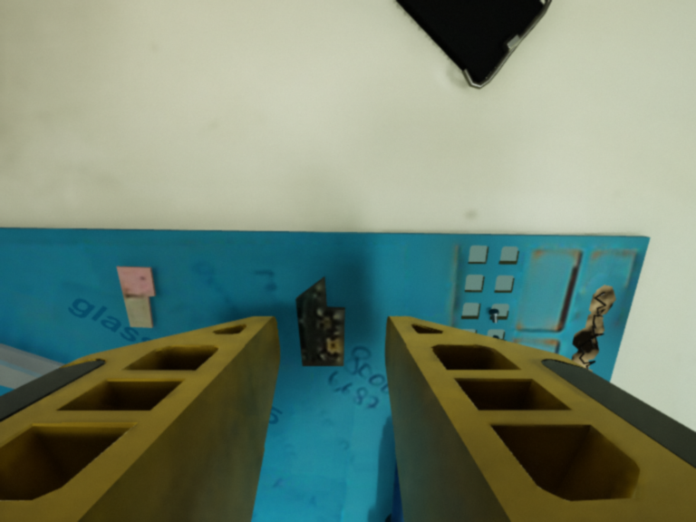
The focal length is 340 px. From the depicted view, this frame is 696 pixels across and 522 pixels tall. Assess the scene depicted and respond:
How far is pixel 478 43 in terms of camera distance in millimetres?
79

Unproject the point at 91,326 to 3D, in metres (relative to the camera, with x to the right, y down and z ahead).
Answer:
(-0.074, 0.019, 0.097)

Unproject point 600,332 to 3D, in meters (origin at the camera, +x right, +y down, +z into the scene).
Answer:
(0.077, 0.022, 0.102)

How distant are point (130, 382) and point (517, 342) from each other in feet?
0.327

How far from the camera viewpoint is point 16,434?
0.115 feet

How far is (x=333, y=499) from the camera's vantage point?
118mm

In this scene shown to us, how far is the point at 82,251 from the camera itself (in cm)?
9.0

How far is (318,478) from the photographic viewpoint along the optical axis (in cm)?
11.5

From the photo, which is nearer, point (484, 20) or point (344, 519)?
point (484, 20)

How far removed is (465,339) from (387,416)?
0.059 m

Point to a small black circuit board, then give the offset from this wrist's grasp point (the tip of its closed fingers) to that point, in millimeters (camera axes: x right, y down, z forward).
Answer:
(330, 330), offset (-1, 1, 13)

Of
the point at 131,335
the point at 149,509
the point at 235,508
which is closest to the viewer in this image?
the point at 149,509

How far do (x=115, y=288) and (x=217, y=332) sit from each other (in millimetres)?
46

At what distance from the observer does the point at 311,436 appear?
110mm

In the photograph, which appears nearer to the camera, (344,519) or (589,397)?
(589,397)

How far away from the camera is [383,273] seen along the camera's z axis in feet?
0.311

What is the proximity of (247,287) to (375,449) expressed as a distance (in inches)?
2.74

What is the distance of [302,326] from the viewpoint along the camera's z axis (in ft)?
0.317
